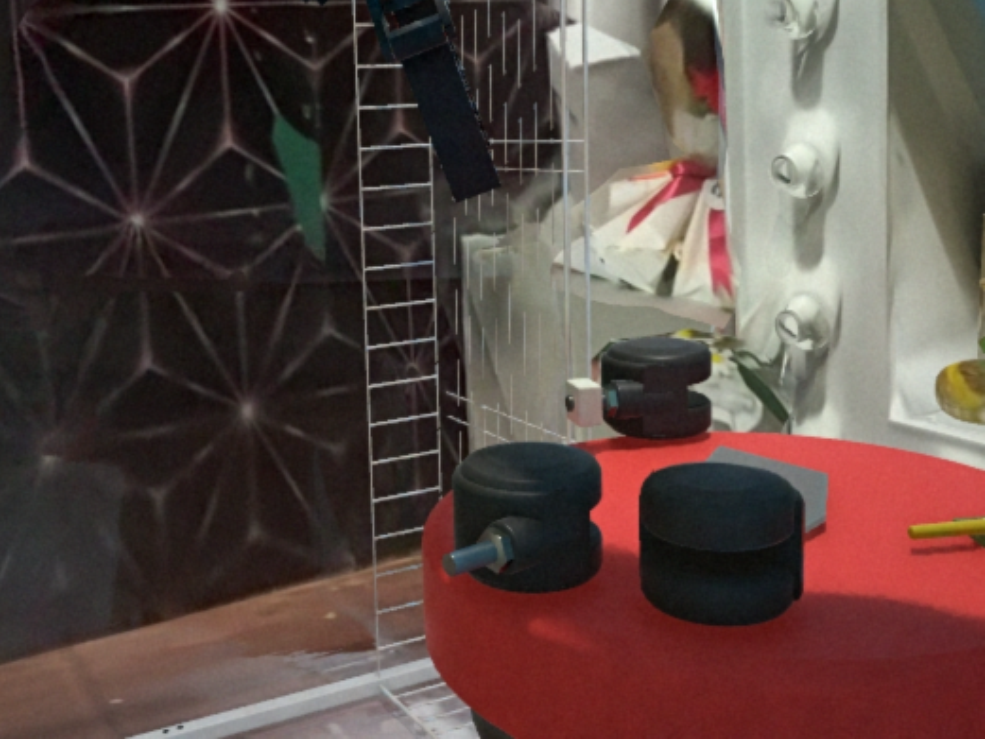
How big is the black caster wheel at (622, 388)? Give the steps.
Actual size ≈ 5.7 cm
Edge pixels: (565, 388), (688, 388)
Apparent size = 688 - 565 = 123 px
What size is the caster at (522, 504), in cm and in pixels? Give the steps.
Actual size ≈ 5.4 cm
Edge pixels: (522, 442), (522, 593)
Apparent size = 593 - 442 = 151 px
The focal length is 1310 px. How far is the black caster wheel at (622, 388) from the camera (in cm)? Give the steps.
Distance from the camera = focal length * actual size / apparent size = 1310 * 5.7 / 123 = 60.7 cm
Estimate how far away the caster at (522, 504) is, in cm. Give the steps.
Distance from the camera = focal length * actual size / apparent size = 1310 * 5.4 / 151 = 46.8 cm
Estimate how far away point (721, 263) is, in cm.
161.7
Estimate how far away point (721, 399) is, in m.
1.575
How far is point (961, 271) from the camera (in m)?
1.493
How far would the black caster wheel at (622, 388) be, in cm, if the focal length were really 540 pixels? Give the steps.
Distance from the camera = focal length * actual size / apparent size = 540 * 5.7 / 123 = 25.0 cm
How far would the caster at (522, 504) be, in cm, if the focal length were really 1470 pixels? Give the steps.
Distance from the camera = focal length * actual size / apparent size = 1470 * 5.4 / 151 = 52.6 cm
